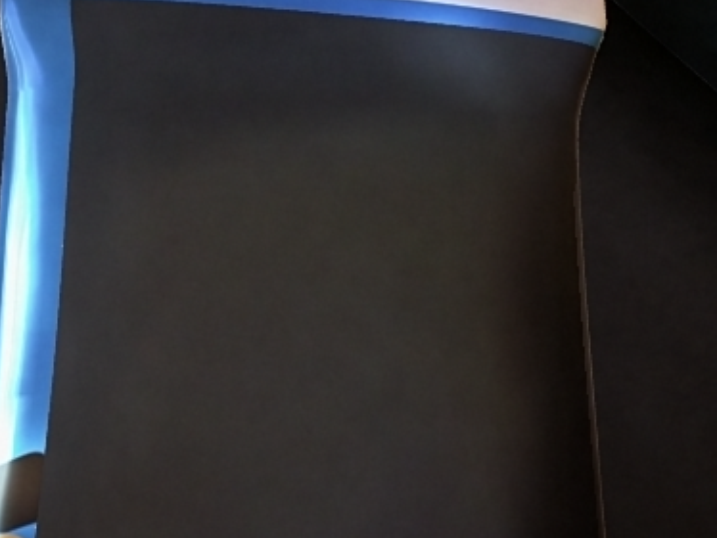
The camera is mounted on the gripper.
**Check whether the distance from the camera to the spot at <43, 389> is below 0.2 m.**
Yes.

**Taking 0.06 m as the threshold, is the spot at <0, 311> beyond it from the camera?**
Yes.

**Give me the depth of the spot at <236, 395>. (in m) No need to be exact. Answer in a sentence.**
The camera is 0.11 m from the spot at <236, 395>.

**is the spot at <273, 14> nearer to camera compared to the spot at <415, 424>**
No.

**Find the distance between the spot at <602, 46> and the camera. (in m) No need to be exact. Tell me briefly.**
Roughly 0.24 m.

**camera to the spot at <39, 496> distance pls
(in m) No need to be exact. Answer in a sentence.**
That's 0.10 m.

